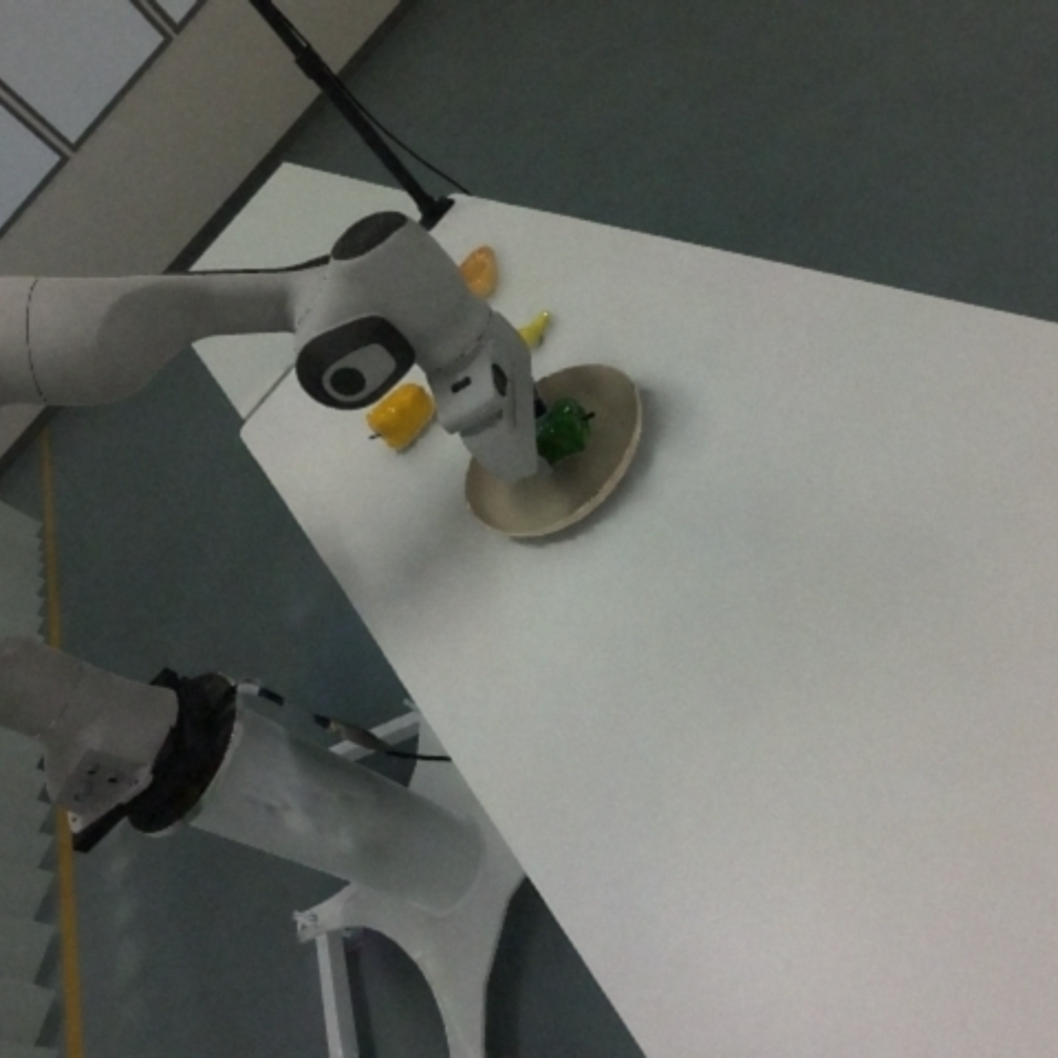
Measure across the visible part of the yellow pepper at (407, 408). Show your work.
Real size: about 8.8 cm
Opposite edges: (379, 437), (425, 391)
Size in pixels = sqrt((425 - 379)^2 + (437 - 391)^2) = 65 px
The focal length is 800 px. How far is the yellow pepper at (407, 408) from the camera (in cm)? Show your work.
Depth = focal length * real size / size in pixels = 800 * 8.8 / 65 = 108.3 cm
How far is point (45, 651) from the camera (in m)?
1.010
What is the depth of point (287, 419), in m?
1.403
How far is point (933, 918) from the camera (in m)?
0.474
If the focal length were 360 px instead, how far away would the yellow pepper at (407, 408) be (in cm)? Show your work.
Depth = focal length * real size / size in pixels = 360 * 8.8 / 65 = 48.7 cm
